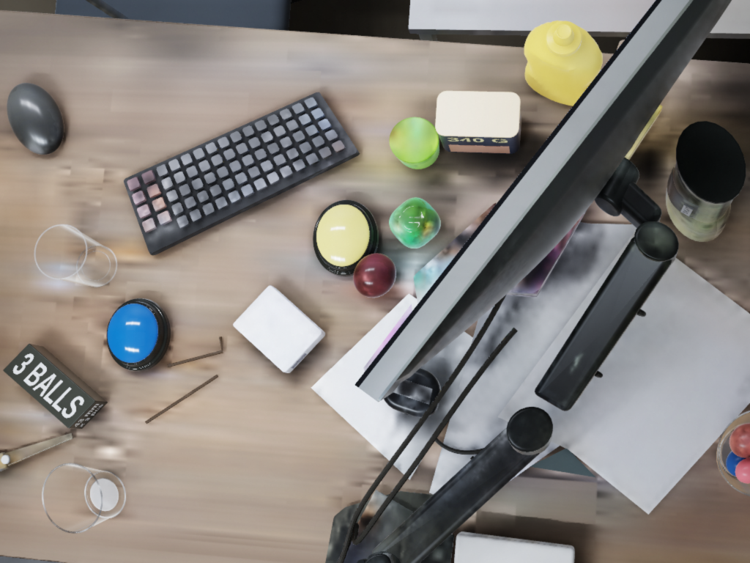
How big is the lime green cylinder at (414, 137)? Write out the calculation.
Physical size: about 6.6 cm
Edge pixels: (414, 117), (414, 168)
Size in pixels = 168 - 117 = 51 px
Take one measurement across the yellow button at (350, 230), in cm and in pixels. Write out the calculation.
Physical size: about 9.1 cm
Edge pixels: (319, 261), (370, 211)
Size in pixels = sqrt((370 - 319)^2 + (261 - 211)^2) = 71 px
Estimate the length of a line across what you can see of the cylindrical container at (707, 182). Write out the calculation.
Physical size: about 7.9 cm
Edge pixels: (670, 173), (740, 190)
Size in pixels = sqrt((740 - 670)^2 + (190 - 173)^2) = 72 px
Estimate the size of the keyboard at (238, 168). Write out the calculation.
Physical size: about 29.5 cm
Edge pixels: (137, 218), (337, 120)
Size in pixels = sqrt((337 - 137)^2 + (218 - 120)^2) = 223 px
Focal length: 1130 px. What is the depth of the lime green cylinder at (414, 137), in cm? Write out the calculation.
Distance = focal length * physical size / size in pixels = 1130 * 6.6 / 51 = 146.2 cm
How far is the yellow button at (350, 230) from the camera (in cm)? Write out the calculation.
Distance = focal length * physical size / size in pixels = 1130 * 9.1 / 71 = 144.8 cm
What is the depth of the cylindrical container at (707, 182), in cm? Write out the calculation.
Distance = focal length * physical size / size in pixels = 1130 * 7.9 / 72 = 124.0 cm
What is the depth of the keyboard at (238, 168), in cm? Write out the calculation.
Distance = focal length * physical size / size in pixels = 1130 * 29.5 / 223 = 149.5 cm
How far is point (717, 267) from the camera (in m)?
1.396
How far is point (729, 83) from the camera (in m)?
1.426
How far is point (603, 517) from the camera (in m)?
1.375
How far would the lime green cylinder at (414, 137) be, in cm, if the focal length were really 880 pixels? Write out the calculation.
Distance = focal length * physical size / size in pixels = 880 * 6.6 / 51 = 113.9 cm
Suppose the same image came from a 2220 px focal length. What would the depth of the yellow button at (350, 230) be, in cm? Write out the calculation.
Distance = focal length * physical size / size in pixels = 2220 * 9.1 / 71 = 284.5 cm
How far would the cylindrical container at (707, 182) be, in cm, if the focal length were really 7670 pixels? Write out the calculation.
Distance = focal length * physical size / size in pixels = 7670 * 7.9 / 72 = 841.6 cm
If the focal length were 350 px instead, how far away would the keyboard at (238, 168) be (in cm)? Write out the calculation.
Distance = focal length * physical size / size in pixels = 350 * 29.5 / 223 = 46.3 cm
